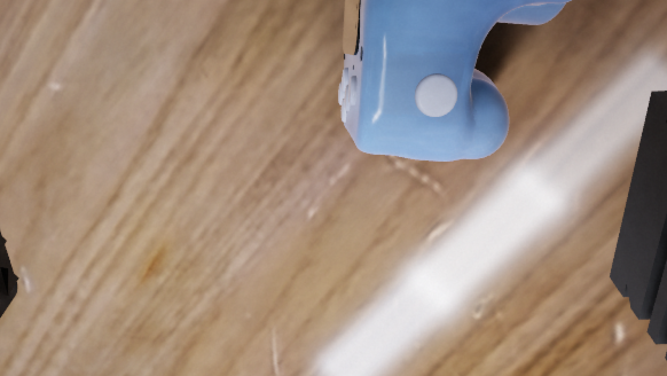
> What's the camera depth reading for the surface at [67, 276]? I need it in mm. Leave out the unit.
202
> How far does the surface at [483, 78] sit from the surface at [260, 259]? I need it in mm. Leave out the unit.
90
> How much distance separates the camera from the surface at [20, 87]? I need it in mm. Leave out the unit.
190
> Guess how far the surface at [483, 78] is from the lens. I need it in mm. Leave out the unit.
123
